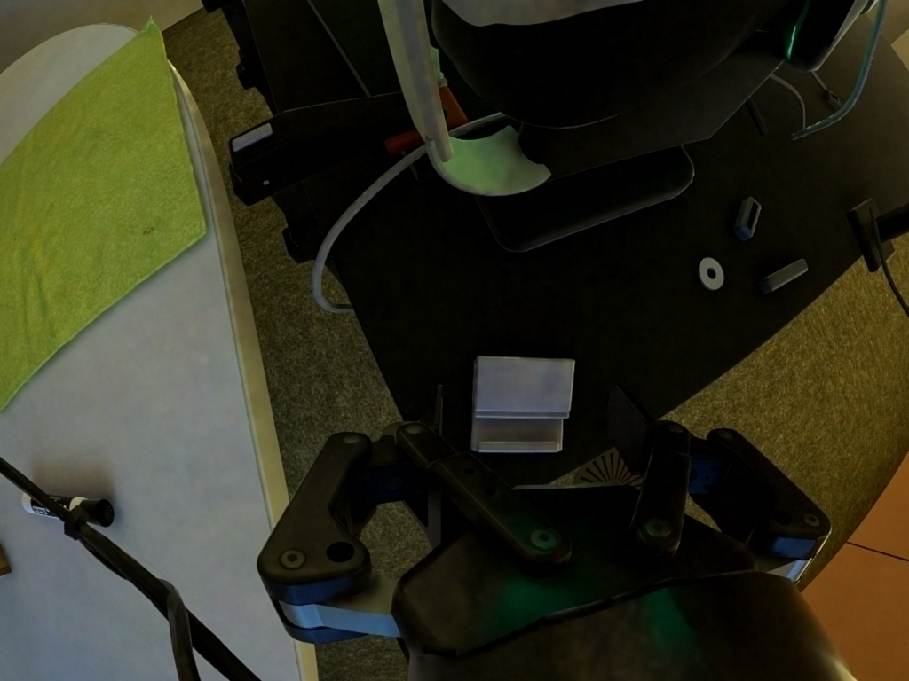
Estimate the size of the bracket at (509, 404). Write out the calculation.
Actual size ≈ 4.4 cm
Opposite edges: (472, 403), (570, 406)
Size in the image = √((570 - 472)² + (406 - 403)²) = 98 px
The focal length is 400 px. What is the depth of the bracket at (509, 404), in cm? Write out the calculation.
Depth = focal length × actual size / size in the image = 400 × 4.4 / 98 = 18.0 cm
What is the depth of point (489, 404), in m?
0.17
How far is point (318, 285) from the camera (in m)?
0.18
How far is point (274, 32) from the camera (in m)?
0.21
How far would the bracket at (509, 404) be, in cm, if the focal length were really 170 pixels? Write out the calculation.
Depth = focal length × actual size / size in the image = 170 × 4.4 / 98 = 7.6 cm
